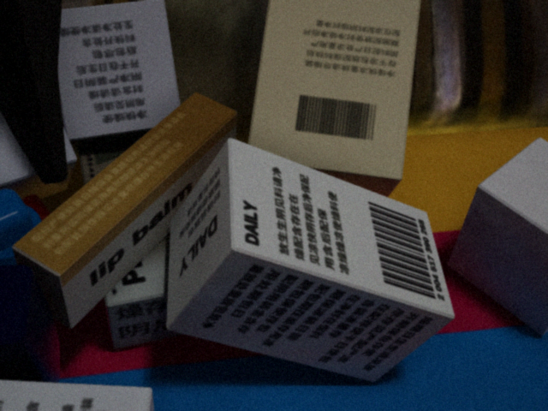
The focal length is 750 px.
Seen from the camera, the white box at pixel <360, 276> lies at a depth of 19.6 centimeters.
The real-world distance between the white box at pixel <360, 276> and the surface at <488, 180> is approximately 6.6 centimeters.
Relative to the surface at <143, 398>, the surface at <488, 180> is further back by 5.9 centimeters.
Between the surface at <173, 295> and the surface at <223, 124>, the distance is 5.9 centimeters.
From the camera's viewpoint, the closer of the surface at <223, 124> and the surface at <243, 307> is the surface at <243, 307>.
